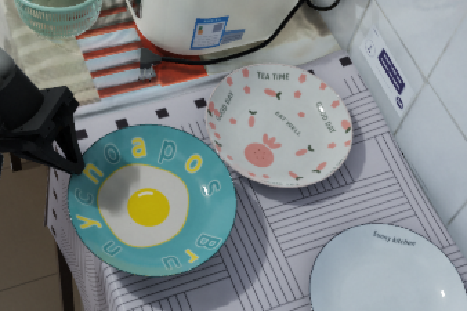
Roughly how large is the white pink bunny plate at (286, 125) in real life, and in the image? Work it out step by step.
Actual span ~ 19.8 cm
Edge pixels: (205, 125), (351, 125)
Span in the image = 351 - 205 = 146 px
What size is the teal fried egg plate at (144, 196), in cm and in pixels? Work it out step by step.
Actual span ~ 19.7 cm
Edge pixels: (67, 201), (237, 201)
Span in the image = 237 - 67 = 170 px
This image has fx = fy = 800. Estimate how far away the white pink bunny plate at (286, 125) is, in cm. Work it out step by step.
Depth = focal length * actual span / span in the image = 800 * 19.8 / 146 = 108.5 cm
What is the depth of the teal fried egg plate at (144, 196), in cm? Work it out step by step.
Depth = focal length * actual span / span in the image = 800 * 19.7 / 170 = 92.7 cm
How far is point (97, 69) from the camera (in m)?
1.099
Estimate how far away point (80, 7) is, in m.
1.045
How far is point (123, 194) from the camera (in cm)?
95.0
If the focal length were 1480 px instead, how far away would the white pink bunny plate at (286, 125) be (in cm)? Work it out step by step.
Depth = focal length * actual span / span in the image = 1480 * 19.8 / 146 = 200.7 cm
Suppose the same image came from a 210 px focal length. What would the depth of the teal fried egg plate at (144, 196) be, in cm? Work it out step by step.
Depth = focal length * actual span / span in the image = 210 * 19.7 / 170 = 24.3 cm
